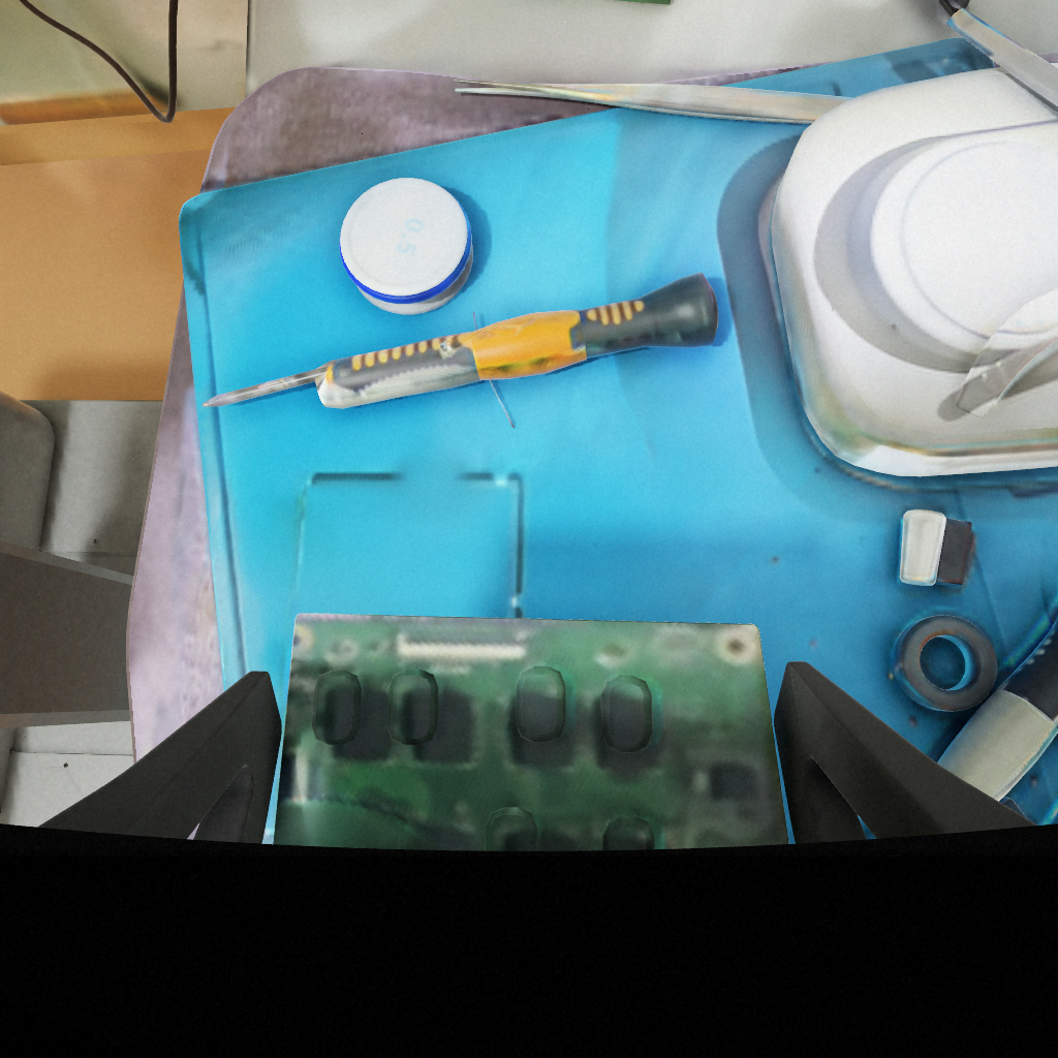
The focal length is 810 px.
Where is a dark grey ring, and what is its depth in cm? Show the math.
Location: (974, 687)
Edge pixels: (944, 615), (944, 710)
Span in the image = 710 - 615 = 95 px
Actual span ≈ 2.2 cm
Depth = focal length · actual span / span in the image = 810 · 2.2 / 95 = 18.8 cm
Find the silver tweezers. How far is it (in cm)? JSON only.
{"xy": [653, 97], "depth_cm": 22.2}
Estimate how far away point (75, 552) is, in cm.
78.9
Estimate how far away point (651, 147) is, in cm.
22.6
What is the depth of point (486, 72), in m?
0.241
